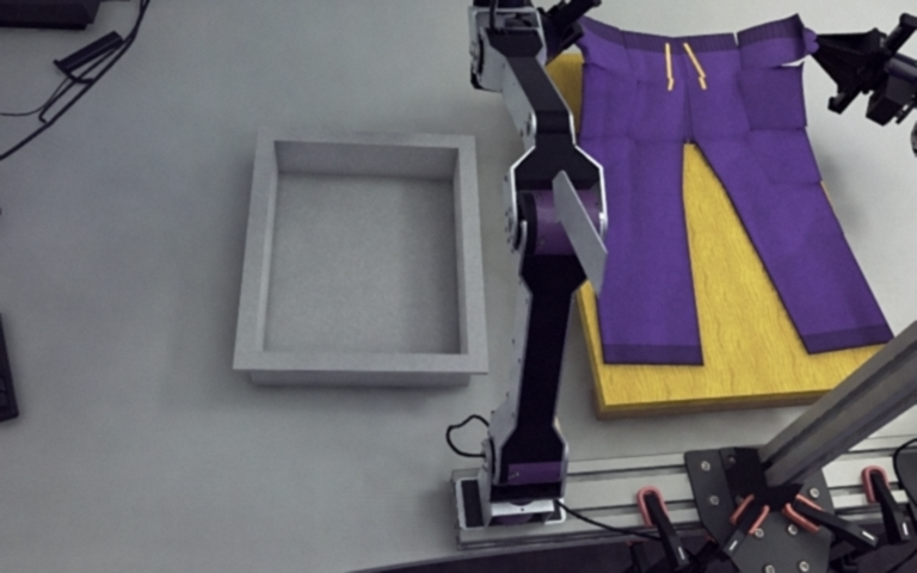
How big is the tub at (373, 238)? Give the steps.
Real span ≈ 28.4 cm
Edges: (244, 254), (482, 264)
Span in the image = sqrt((482 - 244)^2 + (264 - 254)^2) = 238 px
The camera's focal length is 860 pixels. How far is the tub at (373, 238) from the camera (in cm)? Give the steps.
Depth = focal length * real span / span in the image = 860 * 28.4 / 238 = 102.6 cm
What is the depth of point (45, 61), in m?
1.227
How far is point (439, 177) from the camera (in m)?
1.186
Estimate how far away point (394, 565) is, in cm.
92.9
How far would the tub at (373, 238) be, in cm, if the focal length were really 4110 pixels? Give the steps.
Depth = focal length * real span / span in the image = 4110 * 28.4 / 238 = 490.4 cm
